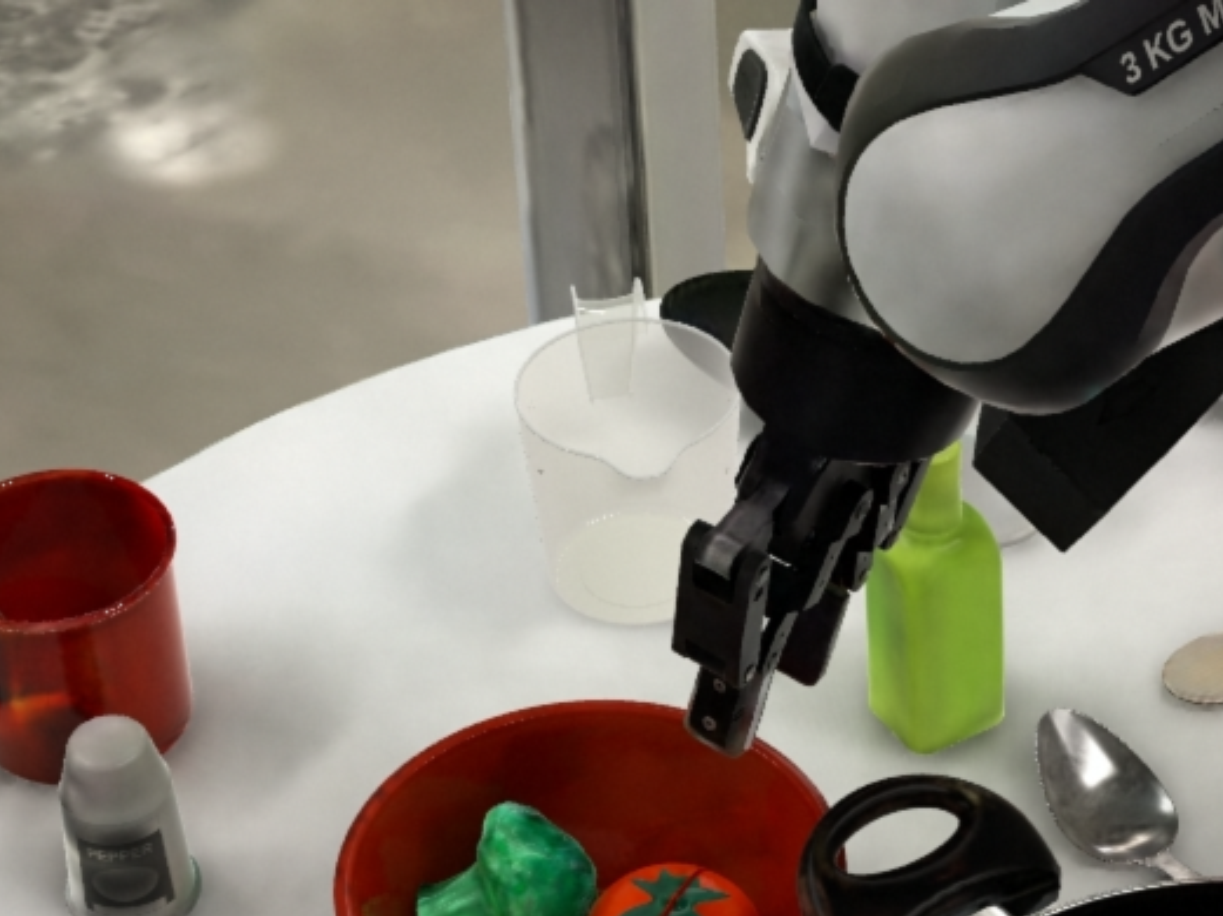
The physical length of the spoon at pixel <1088, 771> comes to roughly 0.07 m.
Relative to the camera, the wooden utensil at pixel <1203, 665> sits at a depth of 1.41 m.
